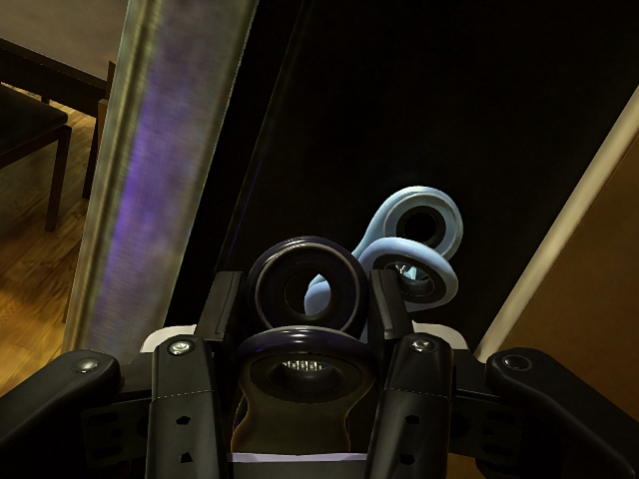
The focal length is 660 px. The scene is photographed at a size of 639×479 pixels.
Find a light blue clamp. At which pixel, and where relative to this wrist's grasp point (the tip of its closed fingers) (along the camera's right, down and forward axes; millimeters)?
[386, 248], offset (25, -14, 33)

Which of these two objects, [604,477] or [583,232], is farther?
[583,232]

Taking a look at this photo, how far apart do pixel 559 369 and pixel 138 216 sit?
19.0 centimetres

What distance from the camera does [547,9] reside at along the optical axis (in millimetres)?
210

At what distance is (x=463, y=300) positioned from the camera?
0.267 metres

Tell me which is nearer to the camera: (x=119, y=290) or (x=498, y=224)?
(x=498, y=224)

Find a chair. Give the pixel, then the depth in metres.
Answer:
(16, 139), 1.890 metres

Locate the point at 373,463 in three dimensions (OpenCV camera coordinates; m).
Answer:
(0.008, 0.033, 0.098)

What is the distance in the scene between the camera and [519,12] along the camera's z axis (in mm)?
212

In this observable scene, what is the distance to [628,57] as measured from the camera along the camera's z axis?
8.44 inches

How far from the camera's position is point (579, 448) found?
111 millimetres

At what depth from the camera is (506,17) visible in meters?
0.213

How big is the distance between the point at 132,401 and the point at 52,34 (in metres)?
1.926

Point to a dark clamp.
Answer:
(284, 381)

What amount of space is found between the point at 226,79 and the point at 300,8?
0.036 meters

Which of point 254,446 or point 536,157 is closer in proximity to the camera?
point 254,446

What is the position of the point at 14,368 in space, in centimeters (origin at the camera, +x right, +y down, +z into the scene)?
(-81.6, 34.6, 177.6)

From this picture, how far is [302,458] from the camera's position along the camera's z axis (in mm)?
110

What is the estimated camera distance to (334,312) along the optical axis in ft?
0.573

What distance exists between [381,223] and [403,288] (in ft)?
0.090
